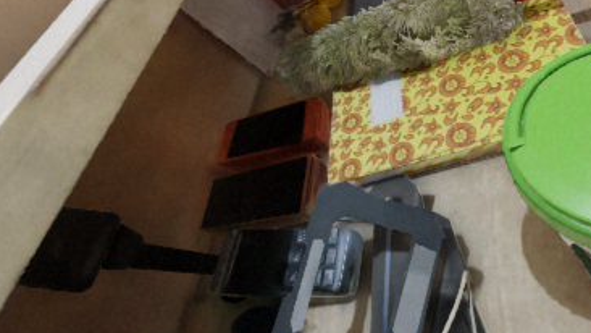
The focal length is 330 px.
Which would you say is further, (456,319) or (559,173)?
(456,319)

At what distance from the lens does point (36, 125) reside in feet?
0.701

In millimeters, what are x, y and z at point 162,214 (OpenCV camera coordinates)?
(-174, 62, 560)

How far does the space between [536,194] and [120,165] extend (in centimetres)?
51.9

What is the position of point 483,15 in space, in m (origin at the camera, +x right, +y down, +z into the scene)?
(0.198, -0.158, 0.288)

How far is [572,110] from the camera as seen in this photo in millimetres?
132

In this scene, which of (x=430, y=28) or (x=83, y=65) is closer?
(x=83, y=65)

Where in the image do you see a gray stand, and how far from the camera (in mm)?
(393, 206), 289 mm

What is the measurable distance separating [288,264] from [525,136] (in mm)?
297

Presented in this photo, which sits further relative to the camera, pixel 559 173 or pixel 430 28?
pixel 430 28

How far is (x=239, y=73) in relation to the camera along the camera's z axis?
26.97 inches

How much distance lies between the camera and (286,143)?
1.612ft

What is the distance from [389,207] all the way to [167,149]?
0.398m

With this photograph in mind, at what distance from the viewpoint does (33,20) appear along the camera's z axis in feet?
1.591

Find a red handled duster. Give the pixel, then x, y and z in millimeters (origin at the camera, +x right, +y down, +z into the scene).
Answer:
(452, 28), at (174, -151, 312)

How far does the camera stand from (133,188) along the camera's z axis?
538 millimetres

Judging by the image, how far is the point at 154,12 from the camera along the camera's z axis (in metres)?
0.263

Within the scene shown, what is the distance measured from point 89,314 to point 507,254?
1.577 feet

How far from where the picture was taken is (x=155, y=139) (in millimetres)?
565
